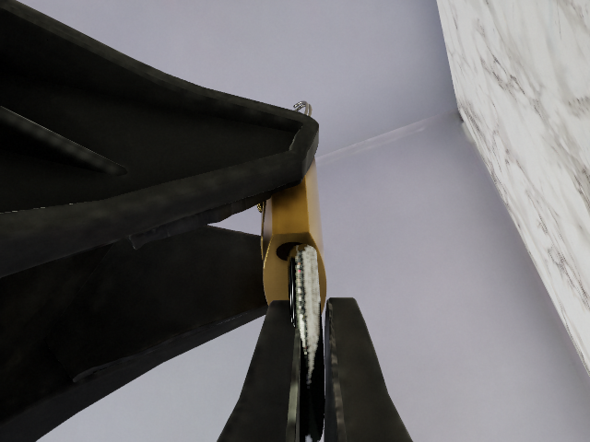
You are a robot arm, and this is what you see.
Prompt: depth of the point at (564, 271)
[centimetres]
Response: 46.7 cm.

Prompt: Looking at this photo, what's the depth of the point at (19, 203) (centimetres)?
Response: 10.4 cm.

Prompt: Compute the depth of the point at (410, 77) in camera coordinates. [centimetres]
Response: 78.2 cm.

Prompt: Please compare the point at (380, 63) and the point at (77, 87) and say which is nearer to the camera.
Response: The point at (77, 87).

